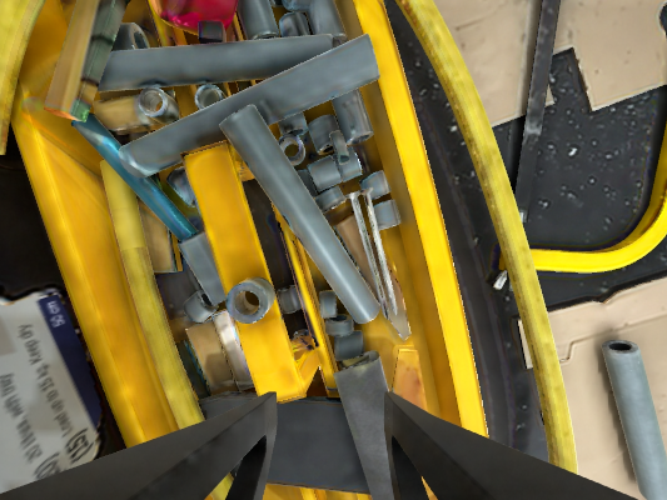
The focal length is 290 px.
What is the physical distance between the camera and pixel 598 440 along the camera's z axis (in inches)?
8.31

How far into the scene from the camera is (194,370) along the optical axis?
0.21 meters

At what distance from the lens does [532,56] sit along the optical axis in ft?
0.62

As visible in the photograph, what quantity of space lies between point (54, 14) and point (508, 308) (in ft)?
1.17

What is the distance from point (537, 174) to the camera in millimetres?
198

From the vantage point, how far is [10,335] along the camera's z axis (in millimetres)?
136

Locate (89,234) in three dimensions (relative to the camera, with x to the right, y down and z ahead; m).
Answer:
(-0.144, -0.009, 0.175)

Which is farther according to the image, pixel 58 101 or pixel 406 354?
pixel 406 354

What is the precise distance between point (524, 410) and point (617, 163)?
0.19 meters

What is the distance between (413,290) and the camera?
0.20m

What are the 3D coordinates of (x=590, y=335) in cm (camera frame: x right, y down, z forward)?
(18.6, 6.2, 20.4)

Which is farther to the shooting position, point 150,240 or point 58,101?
point 150,240

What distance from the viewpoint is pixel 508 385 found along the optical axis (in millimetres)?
211

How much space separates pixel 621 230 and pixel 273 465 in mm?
290

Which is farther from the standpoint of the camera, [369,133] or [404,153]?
[369,133]

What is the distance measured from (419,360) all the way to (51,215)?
9.53 inches

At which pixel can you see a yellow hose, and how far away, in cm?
(488, 158), 14.7 cm

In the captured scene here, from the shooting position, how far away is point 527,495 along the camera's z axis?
0.116ft
